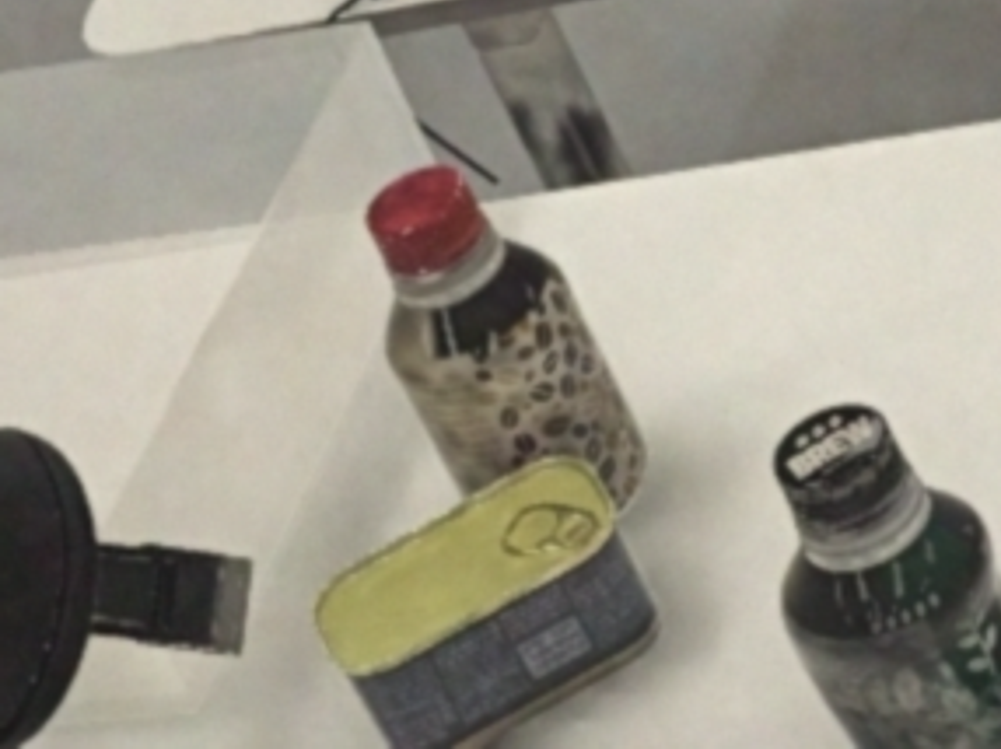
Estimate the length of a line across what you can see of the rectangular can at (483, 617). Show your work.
Real span ~ 9.7 cm
Endpoints: (354, 689), (625, 539)
Apparent span = sqrt((625 - 354)**2 + (689 - 539)**2) = 310 px
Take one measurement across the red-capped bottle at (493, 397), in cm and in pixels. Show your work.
Real span ~ 6.4 cm
Endpoints: (426, 433), (597, 343)
Apparent span = sqrt((597 - 426)**2 + (433 - 343)**2) = 193 px
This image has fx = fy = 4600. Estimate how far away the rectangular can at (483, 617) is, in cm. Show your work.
Distance from the camera = focal length * real span / apparent span = 4600 * 9.7 / 310 = 143.9 cm
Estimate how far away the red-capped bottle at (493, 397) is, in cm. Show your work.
Distance from the camera = focal length * real span / apparent span = 4600 * 6.4 / 193 = 152.5 cm
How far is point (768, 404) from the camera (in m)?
1.56
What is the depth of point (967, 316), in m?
1.56
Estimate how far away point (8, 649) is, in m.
1.07
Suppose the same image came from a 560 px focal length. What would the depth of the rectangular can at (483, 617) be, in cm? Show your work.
Distance from the camera = focal length * real span / apparent span = 560 * 9.7 / 310 = 17.5 cm
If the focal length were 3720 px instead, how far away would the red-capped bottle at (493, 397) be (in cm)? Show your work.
Distance from the camera = focal length * real span / apparent span = 3720 * 6.4 / 193 = 123.4 cm
